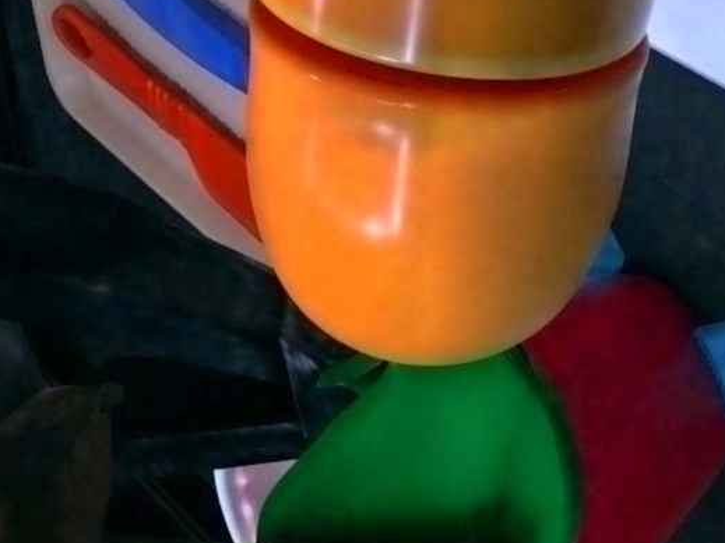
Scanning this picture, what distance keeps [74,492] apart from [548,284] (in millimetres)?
50

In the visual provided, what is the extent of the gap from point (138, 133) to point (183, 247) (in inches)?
14.33

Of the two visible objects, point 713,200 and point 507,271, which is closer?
point 507,271

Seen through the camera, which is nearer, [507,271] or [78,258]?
[507,271]

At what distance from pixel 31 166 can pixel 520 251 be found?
562 millimetres

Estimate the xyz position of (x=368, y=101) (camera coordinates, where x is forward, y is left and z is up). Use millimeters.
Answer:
(107, 0, 14)

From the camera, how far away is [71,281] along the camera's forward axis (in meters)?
0.17

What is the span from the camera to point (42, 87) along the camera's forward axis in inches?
23.22

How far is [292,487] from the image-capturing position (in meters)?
0.14

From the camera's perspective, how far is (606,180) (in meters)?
0.12

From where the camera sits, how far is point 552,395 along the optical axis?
0.14 meters

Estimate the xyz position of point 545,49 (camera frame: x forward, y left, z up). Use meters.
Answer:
(0.103, -0.015, 0.018)

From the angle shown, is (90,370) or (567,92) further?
(90,370)

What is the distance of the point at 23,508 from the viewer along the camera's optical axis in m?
0.08

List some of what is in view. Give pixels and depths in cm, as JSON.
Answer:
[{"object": "toy knife", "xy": [130, 81], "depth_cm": 49.2}]

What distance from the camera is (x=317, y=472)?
14.0cm

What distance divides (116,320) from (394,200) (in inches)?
2.69

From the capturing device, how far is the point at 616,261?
1.113 ft
